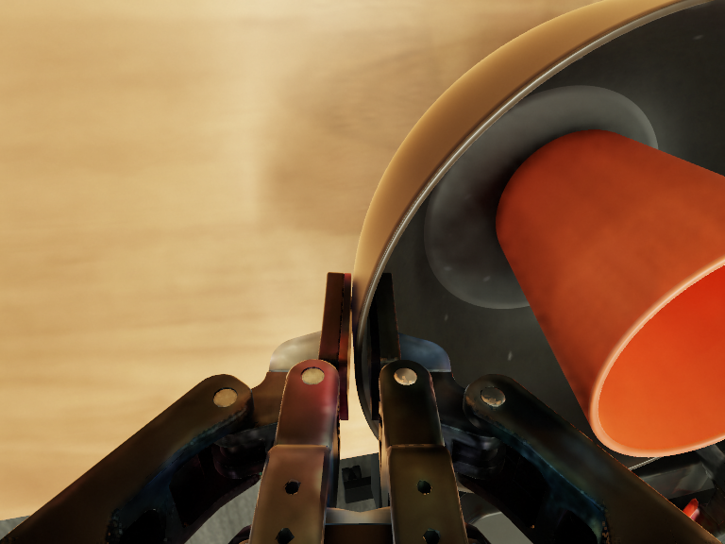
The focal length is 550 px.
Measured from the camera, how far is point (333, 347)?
0.13 metres

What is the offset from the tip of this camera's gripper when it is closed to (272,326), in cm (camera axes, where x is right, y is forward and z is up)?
(-3.8, 7.2, -1.5)

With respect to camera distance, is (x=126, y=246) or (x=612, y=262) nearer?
(x=612, y=262)

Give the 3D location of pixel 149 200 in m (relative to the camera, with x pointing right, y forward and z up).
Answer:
(-0.074, 0.193, 0.025)

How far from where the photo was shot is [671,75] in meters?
0.18

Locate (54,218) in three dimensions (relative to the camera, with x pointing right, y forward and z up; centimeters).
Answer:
(-10.6, 18.9, 1.8)

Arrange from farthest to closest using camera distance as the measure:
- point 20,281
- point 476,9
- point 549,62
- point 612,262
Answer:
point 20,281 → point 476,9 → point 612,262 → point 549,62

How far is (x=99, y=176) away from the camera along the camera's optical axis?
0.604 feet

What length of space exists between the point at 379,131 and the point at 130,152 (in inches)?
3.33

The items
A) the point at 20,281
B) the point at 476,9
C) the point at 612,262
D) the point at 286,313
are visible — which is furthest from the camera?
the point at 286,313

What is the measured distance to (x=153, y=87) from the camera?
6.77 inches

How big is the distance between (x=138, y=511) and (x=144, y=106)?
12.4 cm

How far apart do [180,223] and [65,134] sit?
0.151ft

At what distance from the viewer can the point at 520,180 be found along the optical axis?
0.18 meters

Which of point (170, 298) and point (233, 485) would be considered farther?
point (170, 298)

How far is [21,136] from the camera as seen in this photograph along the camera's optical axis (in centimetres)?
17.2

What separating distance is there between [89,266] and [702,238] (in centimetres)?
19.3

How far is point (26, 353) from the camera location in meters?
0.22

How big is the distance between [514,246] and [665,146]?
0.243 ft

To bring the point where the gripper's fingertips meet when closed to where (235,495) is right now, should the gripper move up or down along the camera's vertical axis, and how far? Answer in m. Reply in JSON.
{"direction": "down", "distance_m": 0.043}

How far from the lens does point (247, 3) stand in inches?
6.46

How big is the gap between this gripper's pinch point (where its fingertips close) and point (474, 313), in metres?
0.08

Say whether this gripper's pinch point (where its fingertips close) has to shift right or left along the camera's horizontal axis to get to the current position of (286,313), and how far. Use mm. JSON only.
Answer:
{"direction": "left", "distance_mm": 32}

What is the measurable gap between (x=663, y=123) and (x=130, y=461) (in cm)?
19.5

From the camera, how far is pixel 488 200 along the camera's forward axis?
0.20 meters

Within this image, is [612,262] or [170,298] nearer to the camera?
[612,262]

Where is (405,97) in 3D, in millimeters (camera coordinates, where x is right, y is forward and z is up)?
(15, 192, 60)
